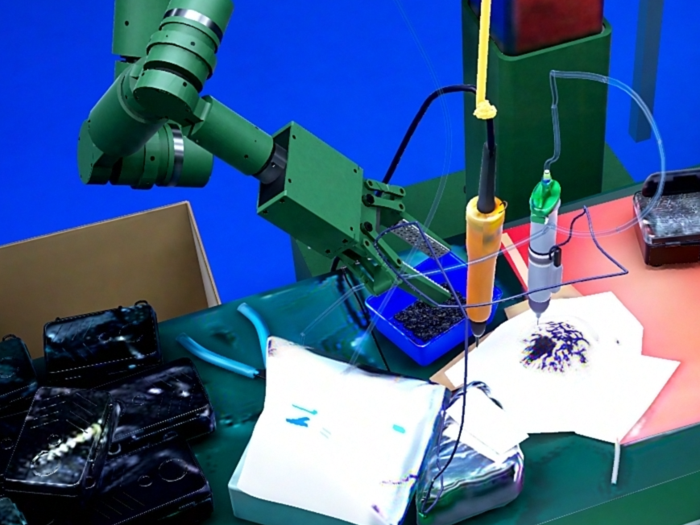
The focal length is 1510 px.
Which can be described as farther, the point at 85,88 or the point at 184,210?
the point at 85,88

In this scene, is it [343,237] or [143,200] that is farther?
[143,200]

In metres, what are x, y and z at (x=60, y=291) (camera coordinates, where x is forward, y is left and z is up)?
(2.344, 0.448, -0.044)

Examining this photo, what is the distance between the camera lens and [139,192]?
2936 mm

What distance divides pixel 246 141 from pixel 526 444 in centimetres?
43.3

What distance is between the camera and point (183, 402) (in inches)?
60.12

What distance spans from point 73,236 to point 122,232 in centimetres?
7.4

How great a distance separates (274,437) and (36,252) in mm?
984

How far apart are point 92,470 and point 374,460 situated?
26.5cm

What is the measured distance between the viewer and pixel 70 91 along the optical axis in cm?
317.1

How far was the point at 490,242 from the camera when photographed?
1.452m

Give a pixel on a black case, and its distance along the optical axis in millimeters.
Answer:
(74, 448), 1430 millimeters

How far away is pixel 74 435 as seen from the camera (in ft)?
4.728

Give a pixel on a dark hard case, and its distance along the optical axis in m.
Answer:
[674,232], 1.648 m

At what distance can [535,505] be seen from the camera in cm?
147.2

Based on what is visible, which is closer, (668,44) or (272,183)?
(272,183)

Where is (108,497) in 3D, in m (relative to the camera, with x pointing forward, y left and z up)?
(1.451, 0.232, -0.225)

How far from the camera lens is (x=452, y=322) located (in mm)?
1634

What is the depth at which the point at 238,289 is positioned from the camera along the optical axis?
2.733m
